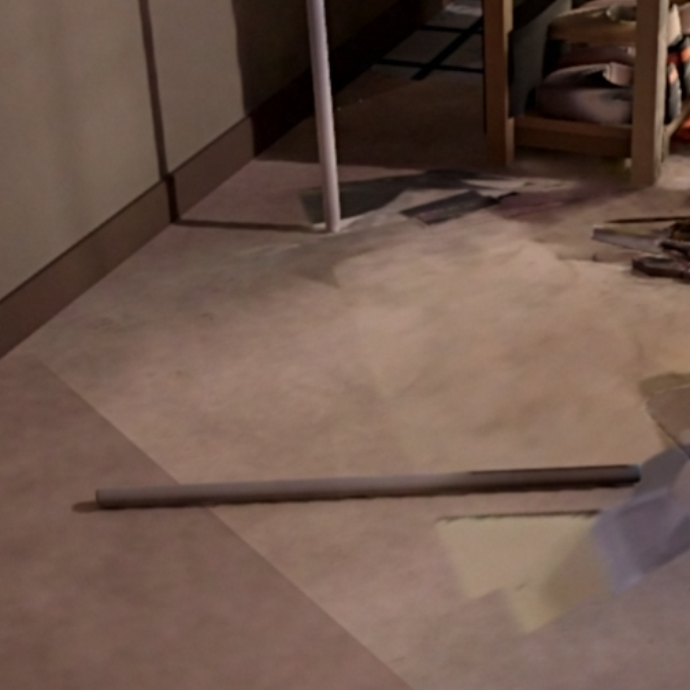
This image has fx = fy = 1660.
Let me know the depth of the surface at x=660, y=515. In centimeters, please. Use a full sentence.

The photo places the surface at x=660, y=515 at a depth of 224cm.

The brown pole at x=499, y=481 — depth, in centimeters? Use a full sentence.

Seen from the camera, the brown pole at x=499, y=481 lies at a depth of 230cm.

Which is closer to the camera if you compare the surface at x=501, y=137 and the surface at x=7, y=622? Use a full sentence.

In this photo, of the surface at x=501, y=137 and the surface at x=7, y=622, the one closer to the camera is the surface at x=7, y=622.

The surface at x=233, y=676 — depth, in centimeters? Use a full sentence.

Seen from the camera, the surface at x=233, y=676 lies at a depth of 200cm.

